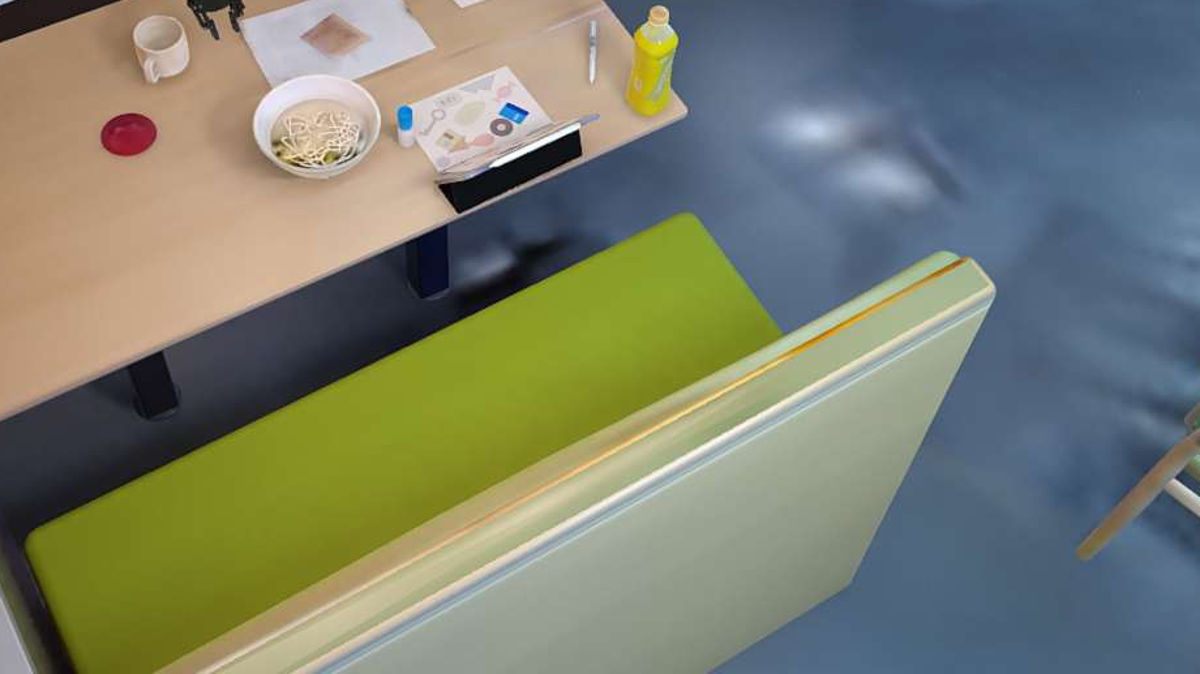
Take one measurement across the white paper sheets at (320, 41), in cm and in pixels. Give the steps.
True span ≈ 28.9 cm
Edge pixels: (258, 63), (410, 12)
Span in the image = √((410 - 258)² + (63 - 12)²) = 160 px
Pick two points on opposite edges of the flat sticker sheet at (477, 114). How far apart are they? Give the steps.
True span ≈ 22.0 cm
Edge pixels: (417, 141), (528, 92)
Span in the image = √((528 - 417)² + (141 - 92)²) = 121 px
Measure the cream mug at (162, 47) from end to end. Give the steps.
True span ≈ 10.9 cm
Edge pixels: (151, 15), (172, 76)
Span in the image = √((172 - 151)² + (76 - 15)²) = 65 px
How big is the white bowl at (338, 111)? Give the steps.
True span ≈ 20.6 cm
Edge pixels: (253, 126), (380, 126)
Span in the image = 380 - 253 = 127 px
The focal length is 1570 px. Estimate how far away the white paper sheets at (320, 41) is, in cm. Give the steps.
Distance from the camera = focal length · true span / span in the image = 1570 · 28.9 / 160 = 283.6 cm
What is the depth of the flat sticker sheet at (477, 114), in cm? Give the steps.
Distance from the camera = focal length · true span / span in the image = 1570 · 22.0 / 121 = 285.5 cm
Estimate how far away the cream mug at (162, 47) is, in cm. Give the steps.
Distance from the camera = focal length · true span / span in the image = 1570 · 10.9 / 65 = 263.3 cm
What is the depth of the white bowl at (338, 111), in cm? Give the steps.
Distance from the camera = focal length · true span / span in the image = 1570 · 20.6 / 127 = 254.7 cm
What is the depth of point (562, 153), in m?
2.655
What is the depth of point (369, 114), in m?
2.601
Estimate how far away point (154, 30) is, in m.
2.721
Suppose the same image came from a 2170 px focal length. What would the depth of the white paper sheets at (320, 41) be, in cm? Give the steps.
Distance from the camera = focal length · true span / span in the image = 2170 · 28.9 / 160 = 392.0 cm
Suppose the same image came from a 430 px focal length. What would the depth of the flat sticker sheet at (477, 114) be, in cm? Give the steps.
Distance from the camera = focal length · true span / span in the image = 430 · 22.0 / 121 = 78.2 cm
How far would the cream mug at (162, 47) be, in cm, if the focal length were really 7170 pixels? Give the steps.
Distance from the camera = focal length · true span / span in the image = 7170 · 10.9 / 65 = 1202.4 cm
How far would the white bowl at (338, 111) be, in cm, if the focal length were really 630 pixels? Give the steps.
Distance from the camera = focal length · true span / span in the image = 630 · 20.6 / 127 = 102.2 cm
